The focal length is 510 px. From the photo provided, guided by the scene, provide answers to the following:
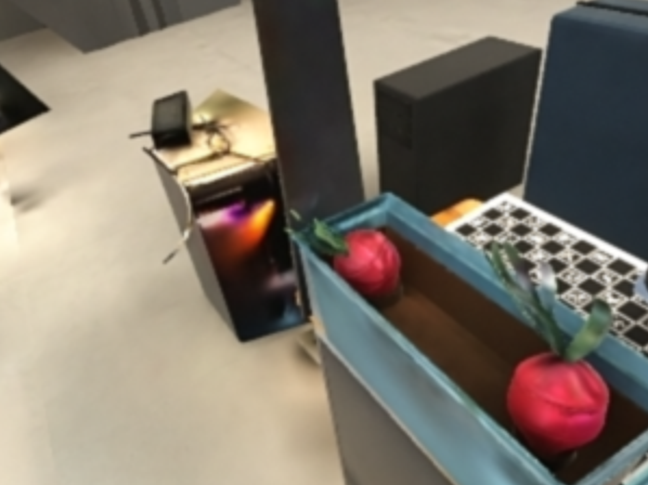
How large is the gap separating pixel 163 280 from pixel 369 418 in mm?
1130

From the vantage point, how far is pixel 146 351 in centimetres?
132.1

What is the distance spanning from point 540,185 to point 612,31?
37.9 cm

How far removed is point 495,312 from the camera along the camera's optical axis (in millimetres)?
365

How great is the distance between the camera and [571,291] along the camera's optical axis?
0.499 meters

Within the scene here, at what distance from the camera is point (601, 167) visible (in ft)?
3.691

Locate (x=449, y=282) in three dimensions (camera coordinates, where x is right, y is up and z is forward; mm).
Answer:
(94, -34, 397)

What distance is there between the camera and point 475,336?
0.390m

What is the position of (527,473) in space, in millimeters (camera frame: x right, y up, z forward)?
(103, -120, 263)

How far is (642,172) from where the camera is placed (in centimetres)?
105.1

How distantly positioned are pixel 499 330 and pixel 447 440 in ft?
0.282

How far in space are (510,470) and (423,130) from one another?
1.182 meters

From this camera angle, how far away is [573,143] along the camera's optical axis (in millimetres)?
1162

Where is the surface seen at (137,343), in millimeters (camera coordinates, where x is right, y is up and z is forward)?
(-517, -286, 1351)

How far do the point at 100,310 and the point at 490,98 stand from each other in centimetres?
126.4

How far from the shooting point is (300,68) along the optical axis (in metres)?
0.423

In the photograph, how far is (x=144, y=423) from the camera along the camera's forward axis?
1.143m
